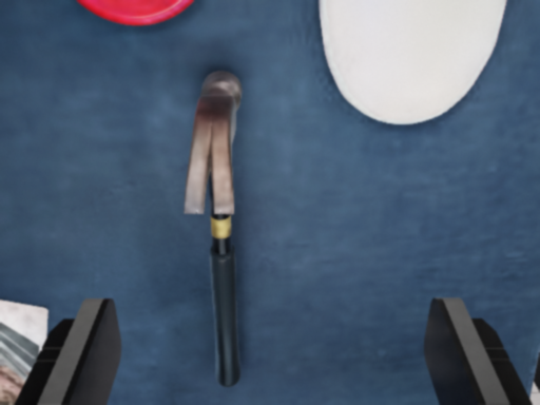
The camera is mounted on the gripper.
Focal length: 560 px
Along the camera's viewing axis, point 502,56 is 0.344 m out.
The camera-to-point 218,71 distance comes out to 0.343 m.
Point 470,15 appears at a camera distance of 0.323 m.
